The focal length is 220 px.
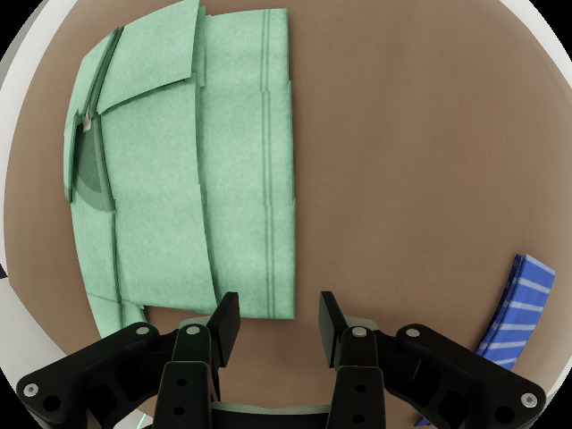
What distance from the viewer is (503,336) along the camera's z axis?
0.14m

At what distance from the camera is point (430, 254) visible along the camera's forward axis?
0.15 m

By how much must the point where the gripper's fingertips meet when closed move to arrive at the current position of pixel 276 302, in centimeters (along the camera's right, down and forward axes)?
(-0.3, 1.1, 3.5)

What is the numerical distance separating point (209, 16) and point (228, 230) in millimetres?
183

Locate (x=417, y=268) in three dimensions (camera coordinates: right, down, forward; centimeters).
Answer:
(10.3, 4.2, 15.0)

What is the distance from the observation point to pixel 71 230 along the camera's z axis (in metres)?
0.15

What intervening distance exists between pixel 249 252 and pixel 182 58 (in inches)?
5.65

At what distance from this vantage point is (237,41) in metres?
0.13

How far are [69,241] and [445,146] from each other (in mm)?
367

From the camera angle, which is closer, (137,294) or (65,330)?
(137,294)

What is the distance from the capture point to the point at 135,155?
0.13 m

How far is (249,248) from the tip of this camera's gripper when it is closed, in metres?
0.05

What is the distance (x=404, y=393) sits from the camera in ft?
0.17

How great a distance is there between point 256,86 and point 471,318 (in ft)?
0.93

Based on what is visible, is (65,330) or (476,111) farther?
(65,330)

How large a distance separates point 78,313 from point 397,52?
421mm

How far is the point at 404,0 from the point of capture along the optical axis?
0.430 ft

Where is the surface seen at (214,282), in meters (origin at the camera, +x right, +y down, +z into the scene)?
(-0.051, 0.048, 0.148)

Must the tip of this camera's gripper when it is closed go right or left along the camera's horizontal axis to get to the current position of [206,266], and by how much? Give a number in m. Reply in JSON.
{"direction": "left", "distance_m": 0.049}

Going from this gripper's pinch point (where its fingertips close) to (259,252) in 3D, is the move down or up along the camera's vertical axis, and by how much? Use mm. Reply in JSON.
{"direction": "up", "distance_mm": 25}

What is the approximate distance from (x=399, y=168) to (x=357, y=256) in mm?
71

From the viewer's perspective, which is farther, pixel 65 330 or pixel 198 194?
pixel 65 330

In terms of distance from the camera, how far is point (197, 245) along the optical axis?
137 mm

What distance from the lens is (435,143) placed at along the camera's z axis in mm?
143

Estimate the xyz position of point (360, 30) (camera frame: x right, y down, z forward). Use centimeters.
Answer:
(6.3, -15.6, 13.7)
